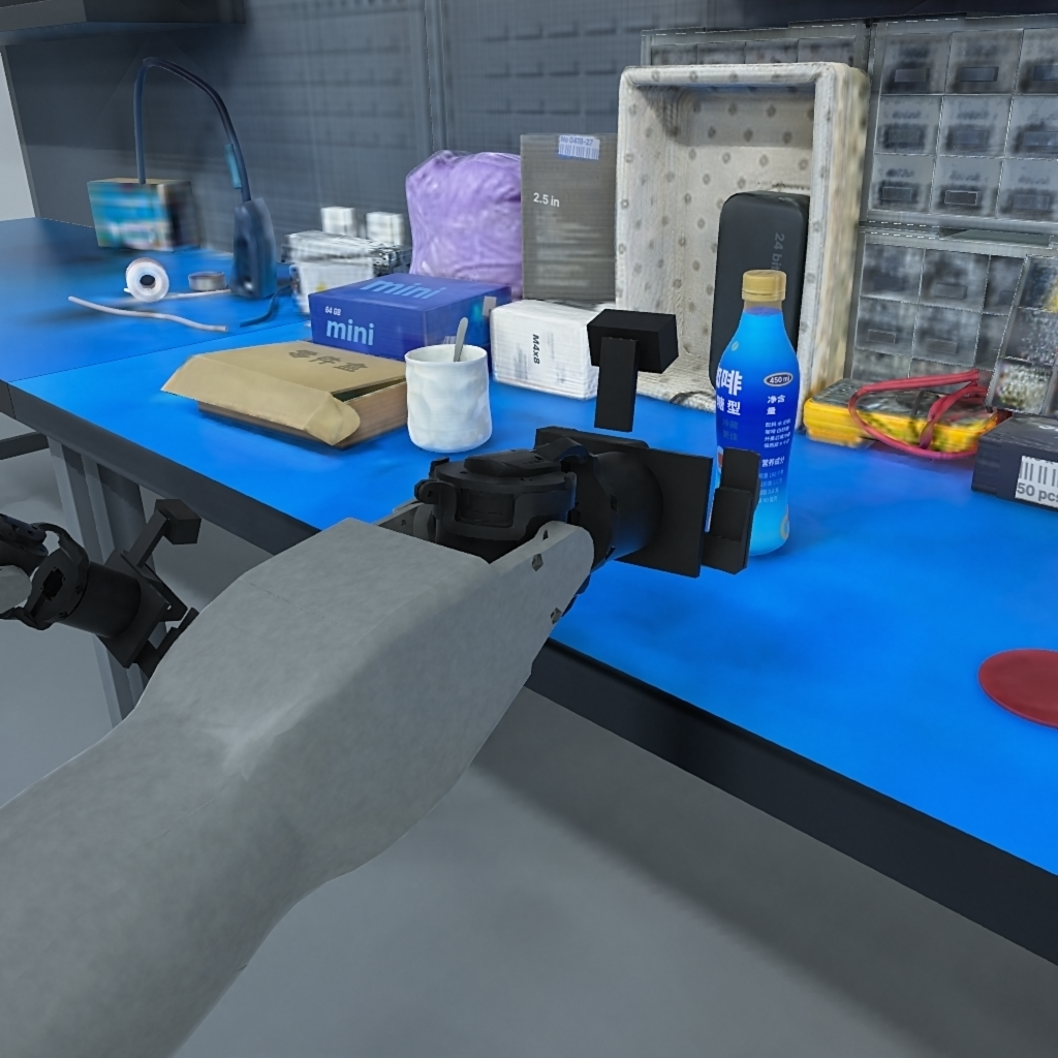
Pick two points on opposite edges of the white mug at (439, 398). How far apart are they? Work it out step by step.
Real span ≈ 8.0 cm
Opposite edges: (407, 400), (488, 396)
Span in the image = √((488 − 407)² + (400 − 396)²) = 81 px
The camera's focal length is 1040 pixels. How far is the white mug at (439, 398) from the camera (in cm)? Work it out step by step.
Depth = focal length × real span / span in the image = 1040 × 8.0 / 81 = 102.7 cm
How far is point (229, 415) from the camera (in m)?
1.143
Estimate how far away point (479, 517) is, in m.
0.446
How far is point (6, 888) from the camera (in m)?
0.313
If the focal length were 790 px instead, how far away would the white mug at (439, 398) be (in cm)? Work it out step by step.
Depth = focal length × real span / span in the image = 790 × 8.0 / 81 = 78.0 cm
